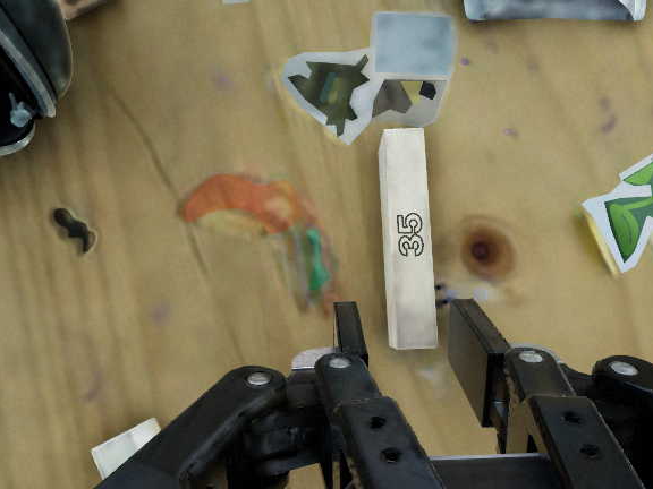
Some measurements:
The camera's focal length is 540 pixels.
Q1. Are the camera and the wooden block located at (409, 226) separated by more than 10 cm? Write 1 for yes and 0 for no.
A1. 1

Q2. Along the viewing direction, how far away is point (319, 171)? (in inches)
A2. 8.3 in

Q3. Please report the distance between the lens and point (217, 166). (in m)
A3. 0.212 m

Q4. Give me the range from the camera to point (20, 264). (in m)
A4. 0.207 m

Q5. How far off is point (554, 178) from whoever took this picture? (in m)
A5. 0.210 m

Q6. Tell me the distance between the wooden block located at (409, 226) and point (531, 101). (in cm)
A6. 7.9 cm

